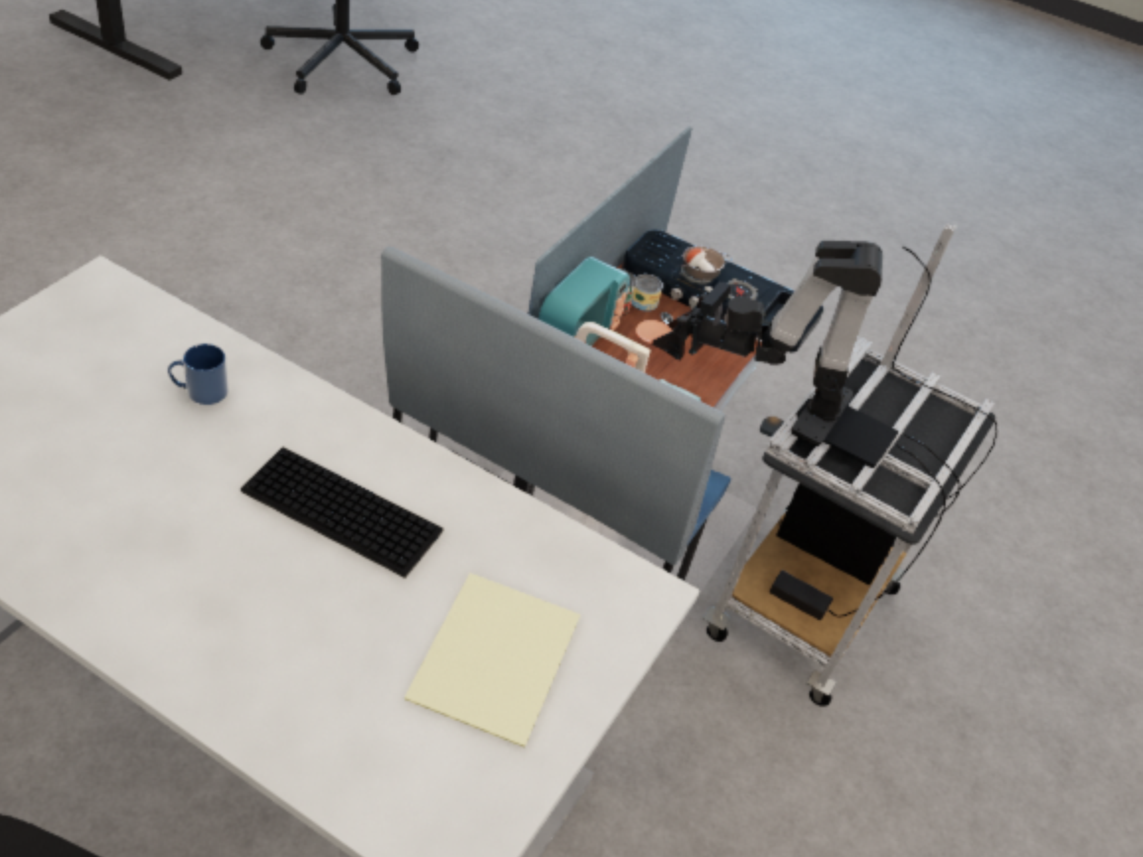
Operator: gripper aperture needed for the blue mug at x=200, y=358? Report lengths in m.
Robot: Something like 0.11 m.
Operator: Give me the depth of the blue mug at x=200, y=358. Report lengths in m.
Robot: The blue mug at x=200, y=358 sits about 2.25 m away.
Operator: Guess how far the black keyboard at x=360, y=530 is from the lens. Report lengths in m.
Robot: Approximately 2.05 m.
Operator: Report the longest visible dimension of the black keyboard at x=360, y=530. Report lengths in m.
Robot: I make the black keyboard at x=360, y=530 about 0.35 m.
